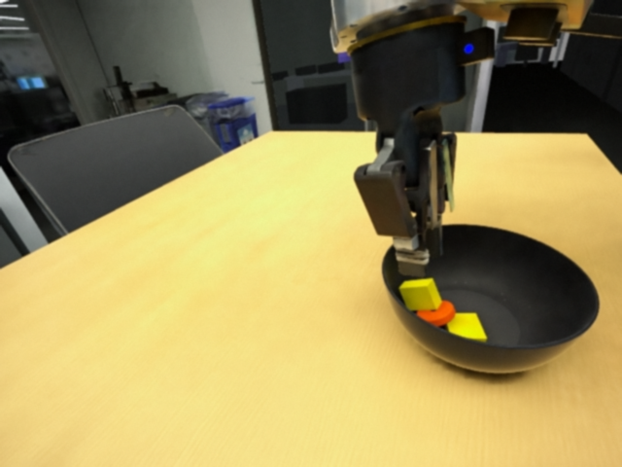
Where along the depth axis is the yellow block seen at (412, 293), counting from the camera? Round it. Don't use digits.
thirty-two centimetres
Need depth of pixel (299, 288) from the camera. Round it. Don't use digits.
forty centimetres
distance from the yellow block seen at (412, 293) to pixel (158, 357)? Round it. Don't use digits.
twenty-seven centimetres
